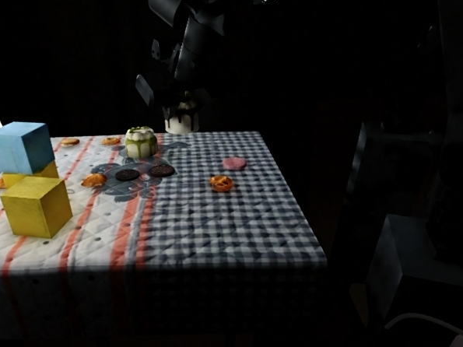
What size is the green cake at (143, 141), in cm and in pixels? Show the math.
Real span ≈ 6.6 cm
Opposite edges: (125, 144), (157, 140)
Span in the image = √((157 − 125)² + (144 − 140)²) = 32 px
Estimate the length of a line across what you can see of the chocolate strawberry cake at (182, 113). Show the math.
Real span ≈ 7.1 cm
Opposite edges: (182, 94), (182, 133)
Span in the image = 133 − 94 = 39 px
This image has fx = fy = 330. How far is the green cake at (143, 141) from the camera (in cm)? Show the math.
Distance = focal length × real span / span in the image = 330 × 6.6 / 32 = 68.1 cm
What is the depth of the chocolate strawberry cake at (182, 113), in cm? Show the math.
Distance = focal length × real span / span in the image = 330 × 7.1 / 39 = 60.1 cm
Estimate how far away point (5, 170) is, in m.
0.50
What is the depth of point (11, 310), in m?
0.43
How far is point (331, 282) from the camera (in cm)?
101.2
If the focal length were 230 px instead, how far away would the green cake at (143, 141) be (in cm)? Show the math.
Distance = focal length × real span / span in the image = 230 × 6.6 / 32 = 47.4 cm
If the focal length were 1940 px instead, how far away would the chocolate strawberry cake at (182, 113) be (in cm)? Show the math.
Distance = focal length × real span / span in the image = 1940 × 7.1 / 39 = 353.2 cm
